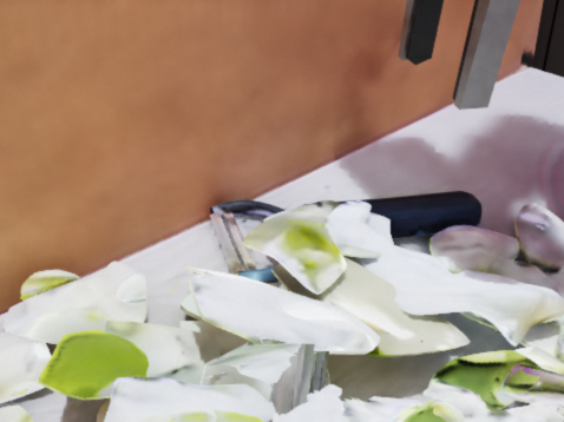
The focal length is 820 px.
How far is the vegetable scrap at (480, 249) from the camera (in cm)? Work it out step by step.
True size ≈ 4.2 cm
Edges: (429, 249), (518, 249)
Size in the image = 518 − 429 = 89 px
Distance from the camera = focal length × true size / size in the image = 820 × 4.2 / 89 = 38.7 cm
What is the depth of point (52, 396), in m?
0.284
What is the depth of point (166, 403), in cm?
21.7
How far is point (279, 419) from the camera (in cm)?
20.9
